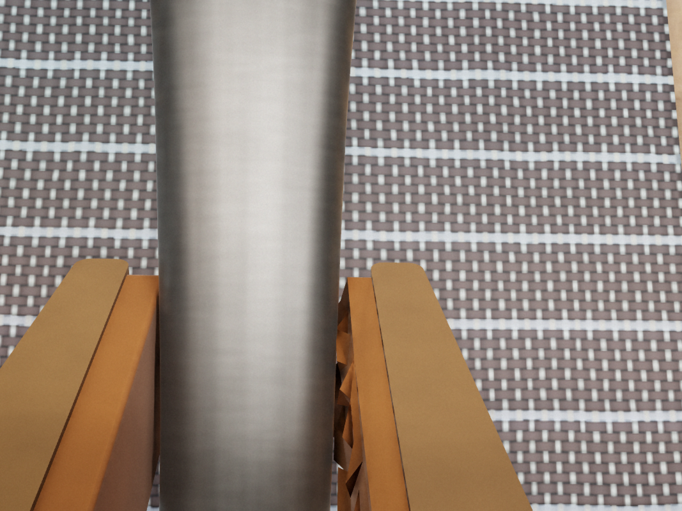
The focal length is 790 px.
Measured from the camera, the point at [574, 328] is 114 mm away.
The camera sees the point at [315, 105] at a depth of 61 mm.
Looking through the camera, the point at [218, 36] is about 60 mm away.
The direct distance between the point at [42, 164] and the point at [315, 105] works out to 67 mm.
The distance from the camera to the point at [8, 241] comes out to 111 mm.
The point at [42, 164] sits 114 mm from the camera.
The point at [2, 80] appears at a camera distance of 116 mm.
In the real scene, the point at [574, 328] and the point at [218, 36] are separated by 74 mm, point to point.
